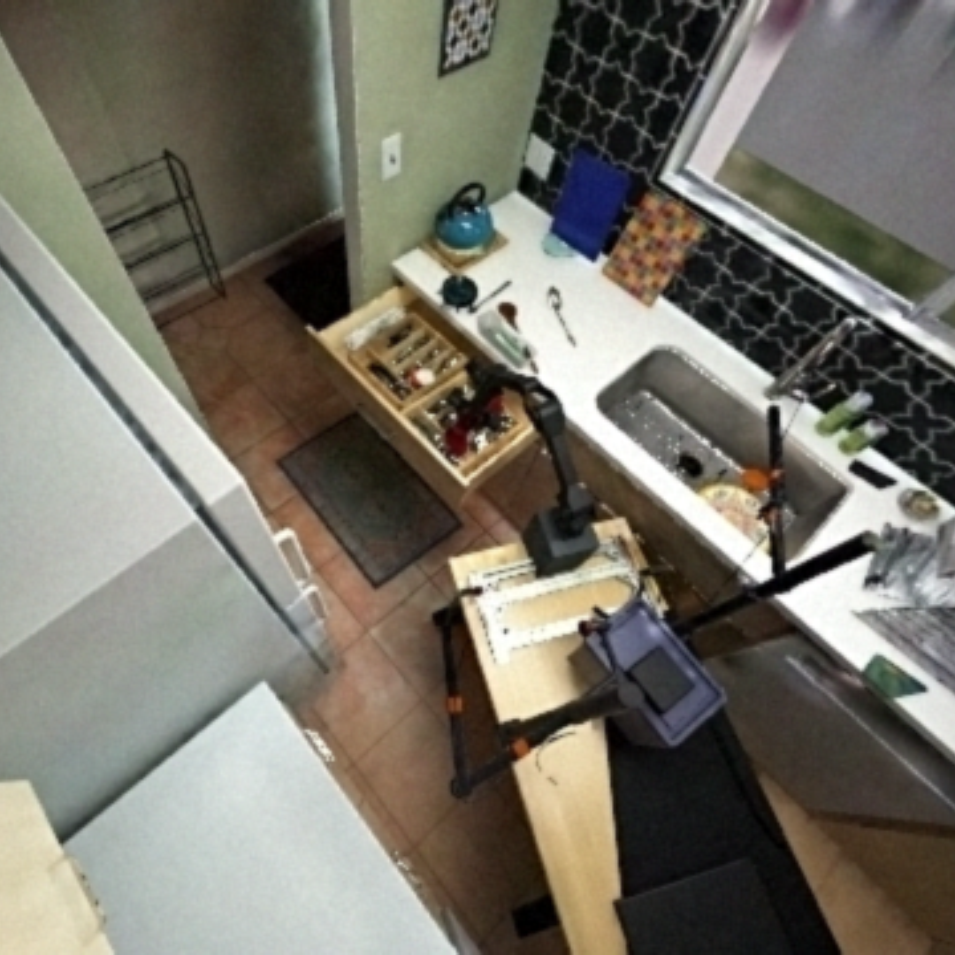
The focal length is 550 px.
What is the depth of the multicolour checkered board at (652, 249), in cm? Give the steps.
Real size: about 21.9 cm
Opposite edges: (625, 231), (678, 266)
Size in the image = sqrt((678 - 625)^2 + (266 - 231)^2) = 64 px
Distance = focal length * real size / size in the image = 550 * 21.9 / 64 = 188.2 cm
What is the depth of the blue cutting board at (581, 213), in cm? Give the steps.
Real size: about 30.2 cm
Opposite edges: (567, 246), (605, 164)
Size in the image = sqrt((605 - 567)^2 + (246 - 164)^2) = 90 px
Distance = focal length * real size / size in the image = 550 * 30.2 / 90 = 184.6 cm
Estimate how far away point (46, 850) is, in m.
0.72
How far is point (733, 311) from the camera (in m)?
1.78
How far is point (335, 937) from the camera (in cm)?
110.3
